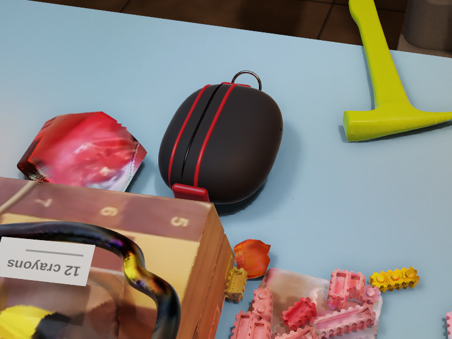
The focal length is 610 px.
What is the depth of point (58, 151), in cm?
35.7
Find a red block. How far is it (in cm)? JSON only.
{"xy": [304, 314], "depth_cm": 28.1}
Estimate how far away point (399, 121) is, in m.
0.35
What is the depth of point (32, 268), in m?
0.22
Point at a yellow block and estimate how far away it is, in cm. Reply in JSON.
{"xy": [381, 281], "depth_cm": 29.2}
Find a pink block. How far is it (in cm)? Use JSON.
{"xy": [359, 313], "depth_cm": 28.3}
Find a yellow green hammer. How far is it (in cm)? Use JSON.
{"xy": [398, 108], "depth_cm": 35.8}
